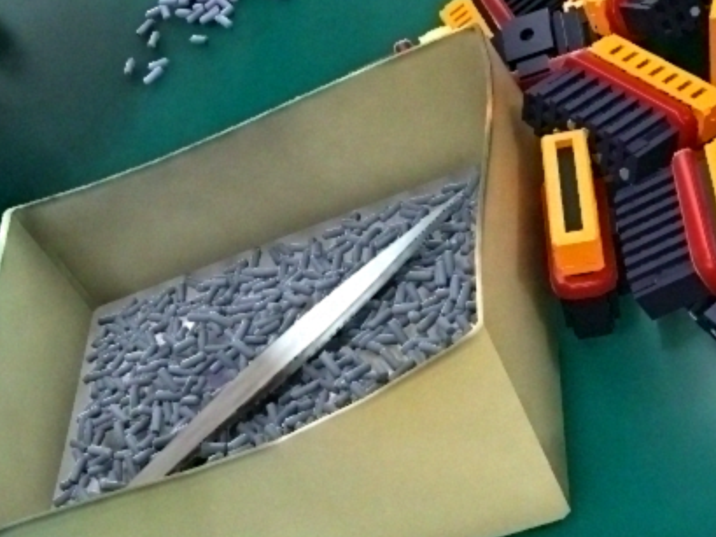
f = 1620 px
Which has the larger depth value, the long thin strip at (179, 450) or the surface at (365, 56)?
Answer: the surface at (365, 56)
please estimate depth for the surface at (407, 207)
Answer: about 40.0cm
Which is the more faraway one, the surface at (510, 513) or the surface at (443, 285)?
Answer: the surface at (443, 285)
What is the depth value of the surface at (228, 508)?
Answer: about 32.5cm
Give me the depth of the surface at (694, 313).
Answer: about 32.7cm
